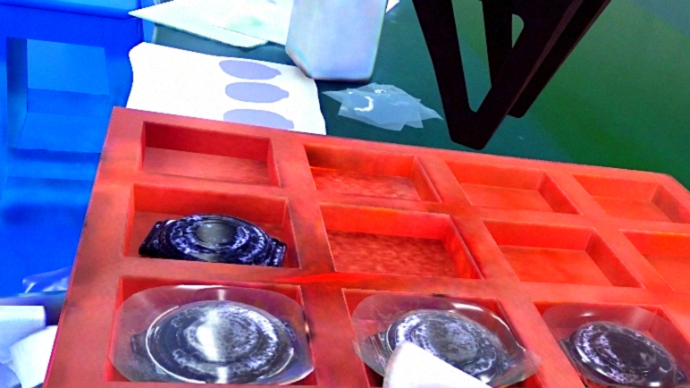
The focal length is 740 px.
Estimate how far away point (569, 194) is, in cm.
42.6
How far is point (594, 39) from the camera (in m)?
0.89
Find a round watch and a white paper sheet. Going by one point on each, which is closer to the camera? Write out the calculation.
Round watch: at (164, 349), depth ≈ 24.2 cm
White paper sheet: at (199, 73), depth ≈ 51.4 cm
Depths: 24.2 < 51.4
Closer to the camera: round watch
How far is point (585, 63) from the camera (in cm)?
78.6
